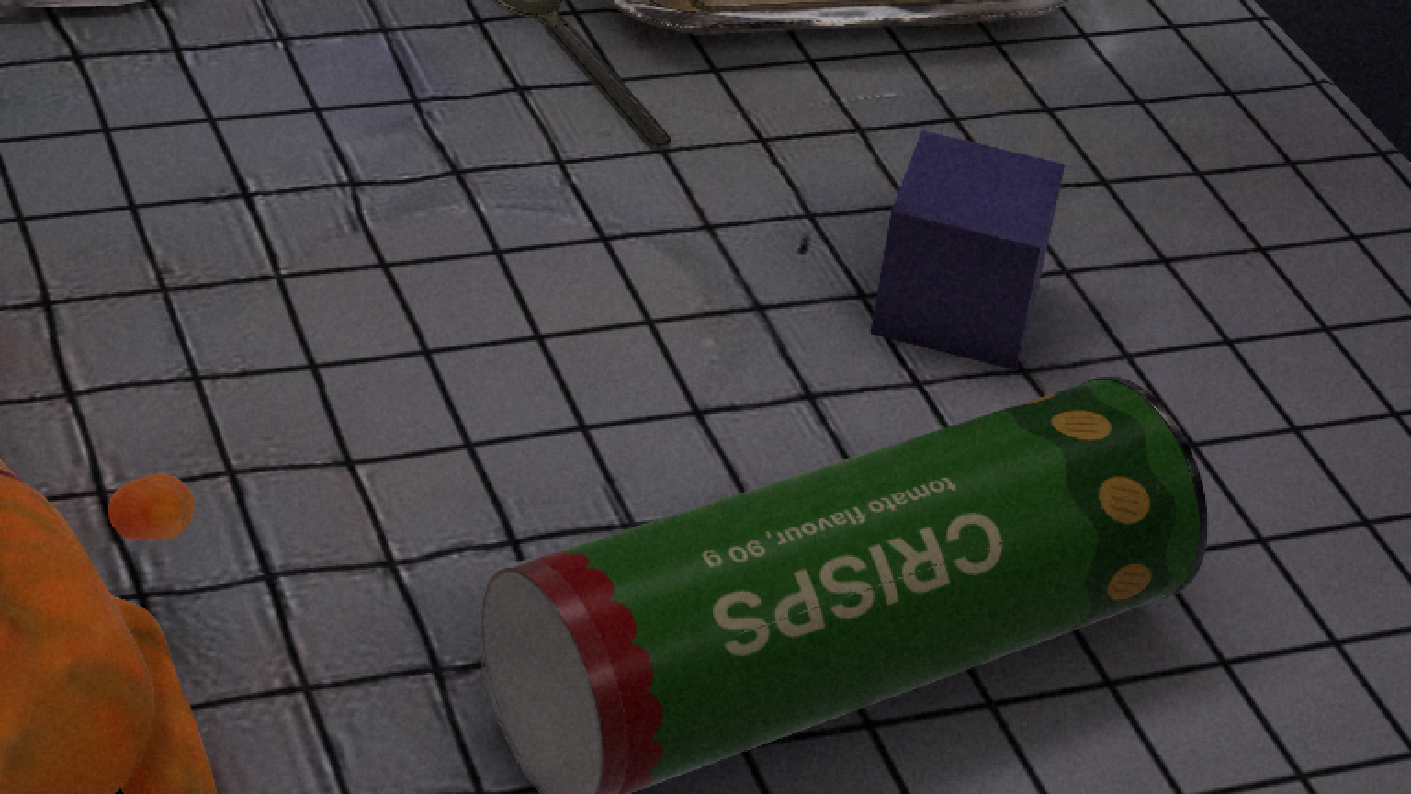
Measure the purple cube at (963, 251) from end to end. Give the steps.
True size ~ 7.2 cm
Opposite edges: (940, 351), (989, 145)
Size in pixels = sqrt((989 - 940)**2 + (351 - 145)**2) = 212 px
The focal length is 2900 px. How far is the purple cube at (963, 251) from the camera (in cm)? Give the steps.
Distance = focal length * true size / size in pixels = 2900 * 7.2 / 212 = 98.5 cm
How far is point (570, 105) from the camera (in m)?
1.070
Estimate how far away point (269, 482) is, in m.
0.890
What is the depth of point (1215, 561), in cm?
90.8
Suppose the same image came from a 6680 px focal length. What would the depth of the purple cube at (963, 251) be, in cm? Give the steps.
Distance = focal length * true size / size in pixels = 6680 * 7.2 / 212 = 226.9 cm
